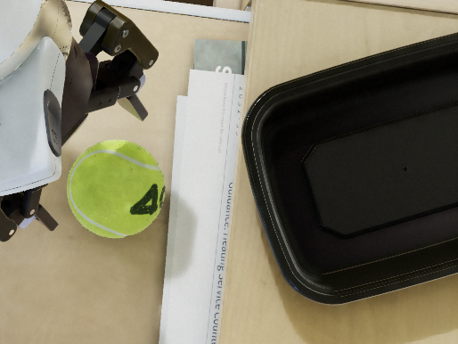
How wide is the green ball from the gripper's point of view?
67 millimetres
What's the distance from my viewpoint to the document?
837 millimetres
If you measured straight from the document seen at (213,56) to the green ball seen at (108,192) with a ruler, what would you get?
146 millimetres
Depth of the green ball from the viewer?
764 millimetres
